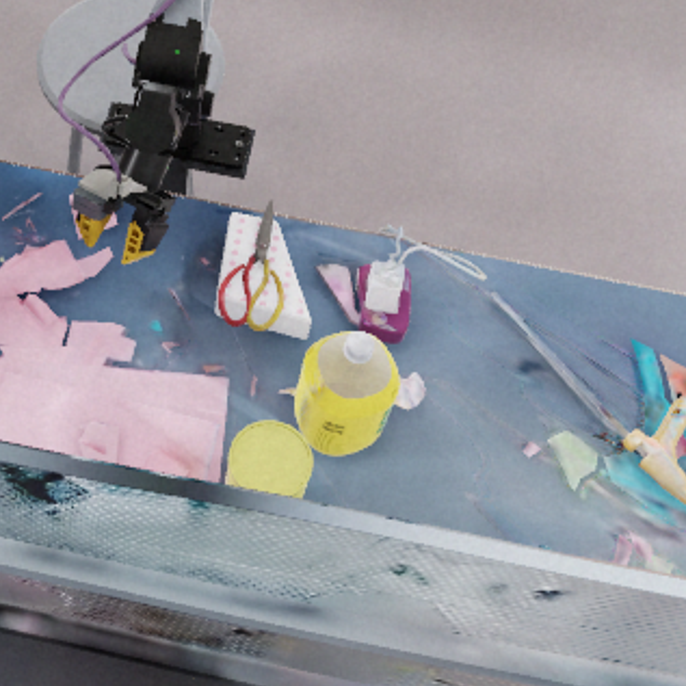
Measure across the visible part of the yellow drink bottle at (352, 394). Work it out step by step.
Actual size ≈ 11.4 cm
Endpoints: (298, 381), (393, 405)
Size in pixels = √((393 − 298)² + (405 − 381)²) = 98 px
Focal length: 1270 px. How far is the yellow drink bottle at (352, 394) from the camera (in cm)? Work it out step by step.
Distance from the camera = focal length × actual size ÷ size in pixels = 1270 × 11.4 ÷ 98 = 147.7 cm
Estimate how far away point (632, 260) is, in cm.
260.9
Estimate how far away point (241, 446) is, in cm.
135.0
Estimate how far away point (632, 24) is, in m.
2.976
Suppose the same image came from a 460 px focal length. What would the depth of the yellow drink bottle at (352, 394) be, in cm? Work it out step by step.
Distance from the camera = focal length × actual size ÷ size in pixels = 460 × 11.4 ÷ 98 = 53.5 cm
